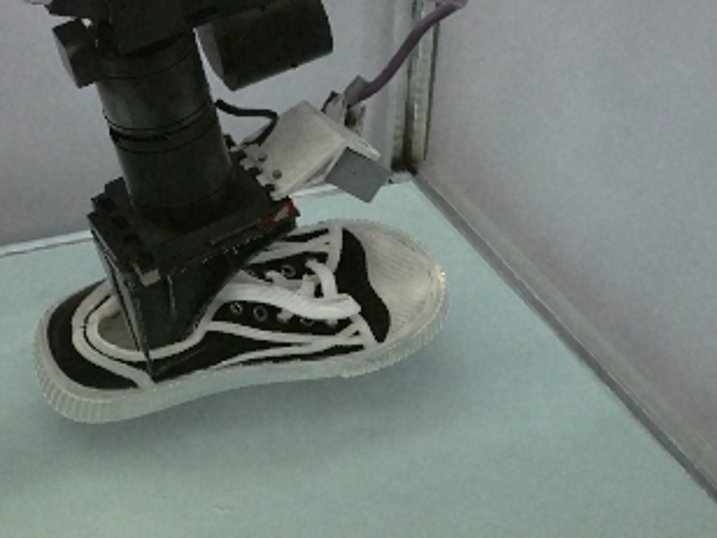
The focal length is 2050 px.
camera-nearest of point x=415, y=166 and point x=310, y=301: point x=310, y=301
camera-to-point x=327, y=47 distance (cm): 108
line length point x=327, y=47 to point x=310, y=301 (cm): 17
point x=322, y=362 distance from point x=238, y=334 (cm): 6
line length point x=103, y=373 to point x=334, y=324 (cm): 14
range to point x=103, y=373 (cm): 115
